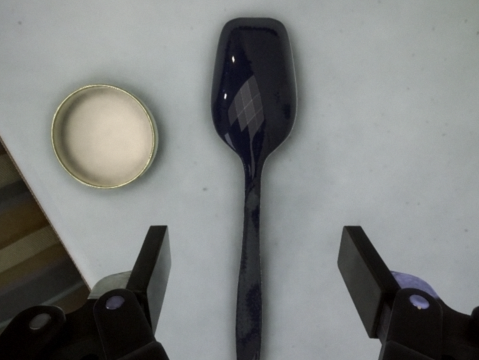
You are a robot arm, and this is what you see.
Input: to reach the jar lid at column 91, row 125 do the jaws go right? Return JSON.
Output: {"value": false}
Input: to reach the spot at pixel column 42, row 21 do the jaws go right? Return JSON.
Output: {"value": false}
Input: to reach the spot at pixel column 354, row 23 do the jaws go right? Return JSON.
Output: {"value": true}
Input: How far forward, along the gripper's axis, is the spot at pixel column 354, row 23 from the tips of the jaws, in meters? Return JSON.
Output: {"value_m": 0.099}
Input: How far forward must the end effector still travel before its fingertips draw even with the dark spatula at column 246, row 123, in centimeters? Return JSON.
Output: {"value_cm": 5.8}
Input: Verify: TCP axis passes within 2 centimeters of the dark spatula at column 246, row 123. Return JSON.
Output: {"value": false}
